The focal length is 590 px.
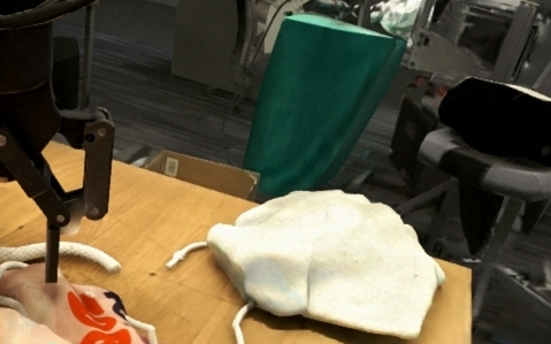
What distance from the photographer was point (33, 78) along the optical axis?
0.281 metres

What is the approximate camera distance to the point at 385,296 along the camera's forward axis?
0.550m

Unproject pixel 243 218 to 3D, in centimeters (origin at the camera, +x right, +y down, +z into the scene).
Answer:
(-3.6, 5.2, 65.4)

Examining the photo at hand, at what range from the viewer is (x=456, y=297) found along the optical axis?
639 mm

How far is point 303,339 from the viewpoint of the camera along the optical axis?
511 mm

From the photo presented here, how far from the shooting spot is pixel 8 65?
26.7 cm

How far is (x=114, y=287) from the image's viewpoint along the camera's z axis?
1.720 feet

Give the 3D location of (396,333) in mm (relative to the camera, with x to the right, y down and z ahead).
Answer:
(99, 135, 496)

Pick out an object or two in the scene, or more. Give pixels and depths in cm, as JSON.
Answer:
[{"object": "white cloth", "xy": [329, 236], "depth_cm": 56.4}]

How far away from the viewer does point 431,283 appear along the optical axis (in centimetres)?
57.4

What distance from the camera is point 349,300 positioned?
542 millimetres
